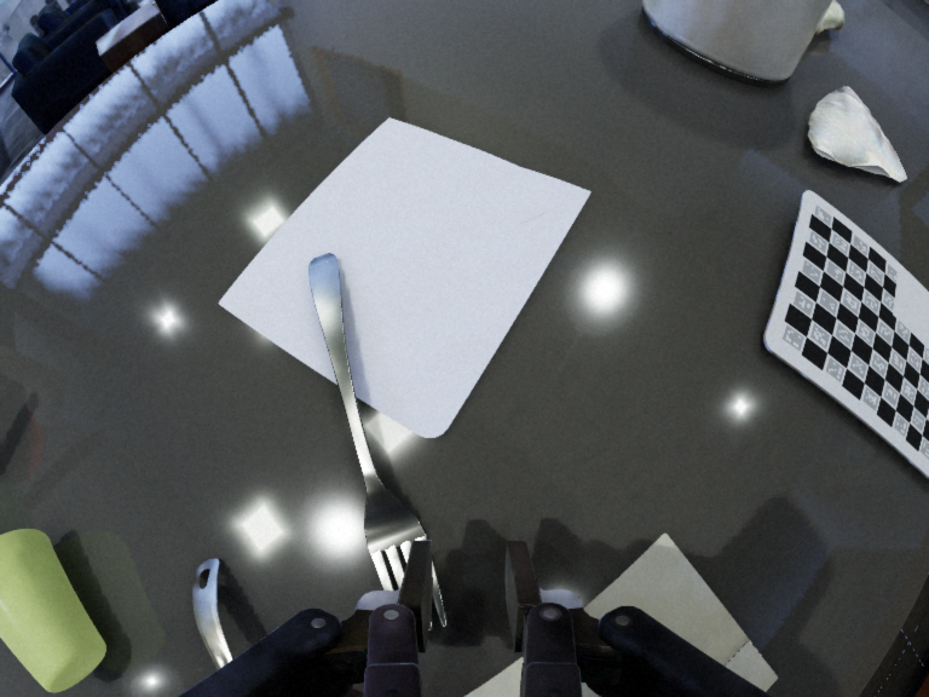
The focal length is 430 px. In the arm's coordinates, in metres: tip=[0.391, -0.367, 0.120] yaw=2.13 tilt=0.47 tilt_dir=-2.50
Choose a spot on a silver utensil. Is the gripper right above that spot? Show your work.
Silver utensil: pixel (390, 533)
Going straight down, the gripper lands at: (471, 548)
Gap right in the picture ≈ -0.037 m
Gap up in the picture ≈ 0.007 m
Picture right, in the arm's axes = (cos(yaw), sin(yaw)) = (cos(2.13), sin(2.13)) = (-0.531, 0.848)
Picture up, in the arm's axes = (-sin(yaw), cos(yaw)) = (-0.848, -0.531)
Move = gap right × picture right + gap up × picture up = -0.037 × (-0.531, 0.848) + 0.007 × (-0.848, -0.531) = (0.014, -0.035) m
Goal = tip + move = (0.391, -0.367) + (0.014, -0.035) = (0.405, -0.402) m
Distance to move = √(0.014² + (-0.035)²) = 0.038 m
Lined up (within 0.02 m)? 0.038 ≥ 0.02, so no
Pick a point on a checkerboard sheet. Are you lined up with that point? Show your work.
Checkerboard sheet: pixel (881, 310)
Going straight down, the gripper lands at: (471, 548)
Gap right in the picture ≈ 0.271 m
Gap up in the picture ≈ 0.110 m
Picture right, in the arm's axes = (cos(yaw), sin(yaw)) = (cos(2.13), sin(2.13)) = (-0.531, 0.848)
Picture up, in the arm's axes = (-sin(yaw), cos(yaw)) = (-0.848, -0.531)
Move = gap right × picture right + gap up × picture up = 0.271 × (-0.531, 0.848) + 0.110 × (-0.848, -0.531) = (-0.237, 0.171) m
Goal = tip + move = (0.391, -0.367) + (-0.237, 0.171) = (0.154, -0.196) m
Distance to move = √((-0.237)² + 0.171²) = 0.292 m
Lined up (within 0.02 m)? 0.292 ≥ 0.02, so no
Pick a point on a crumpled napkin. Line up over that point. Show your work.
Crumpled napkin: pixel (853, 136)
Going straight down, the gripper lands at: (471, 548)
Gap right in the picture ≈ 0.339 m
Gap up in the picture ≈ 0.278 m
Picture right, in the arm's axes = (cos(yaw), sin(yaw)) = (cos(2.13), sin(2.13)) = (-0.531, 0.848)
Picture up, in the arm's axes = (-sin(yaw), cos(yaw)) = (-0.848, -0.531)
Move = gap right × picture right + gap up × picture up = 0.339 × (-0.531, 0.848) + 0.278 × (-0.848, -0.531) = (-0.416, 0.140) m
Goal = tip + move = (0.391, -0.367) + (-0.416, 0.140) = (-0.025, -0.227) m
Distance to move = √((-0.416)² + 0.140²) = 0.439 m
Lined up before moving (within 0.02 m)? 0.439 ≥ 0.02, so no
